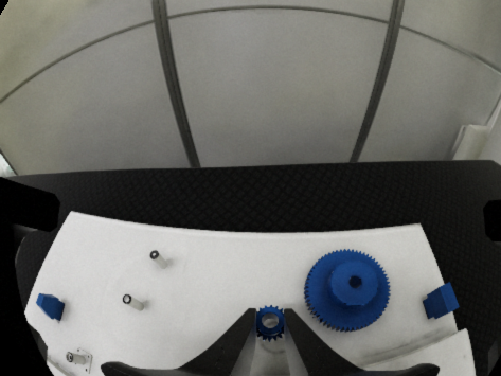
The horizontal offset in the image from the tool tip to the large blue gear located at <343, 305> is 4.7cm right.
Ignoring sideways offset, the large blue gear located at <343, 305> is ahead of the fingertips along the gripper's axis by 1.5cm.
